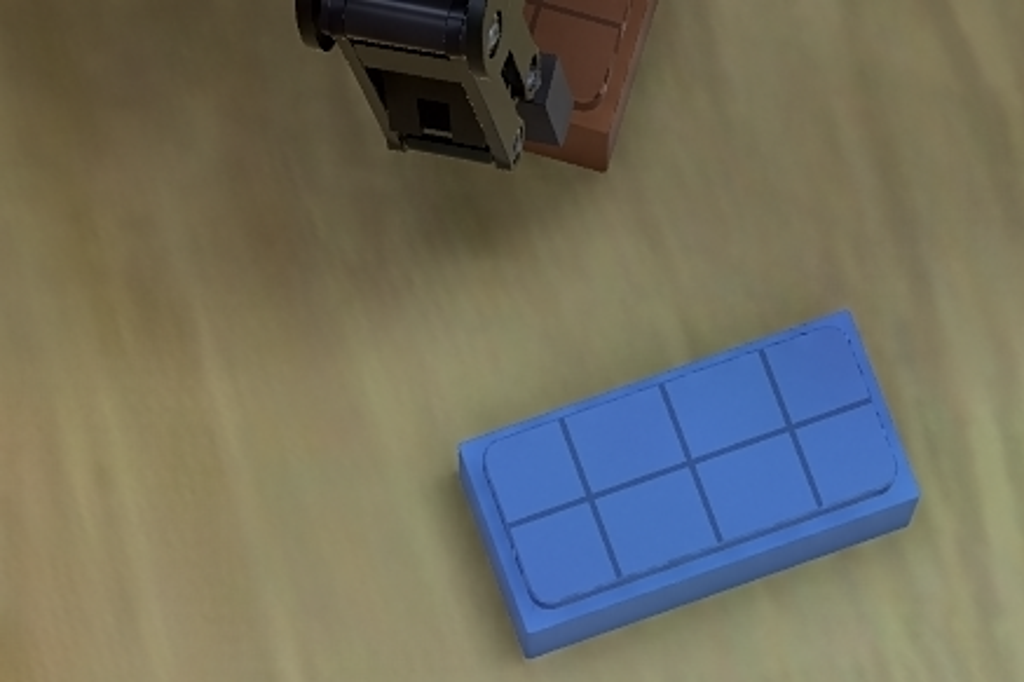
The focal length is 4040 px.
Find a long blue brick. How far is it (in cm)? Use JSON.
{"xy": [626, 516], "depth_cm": 60.3}
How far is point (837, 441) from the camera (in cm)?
60.6
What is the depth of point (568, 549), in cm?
60.2
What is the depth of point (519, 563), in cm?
60.3
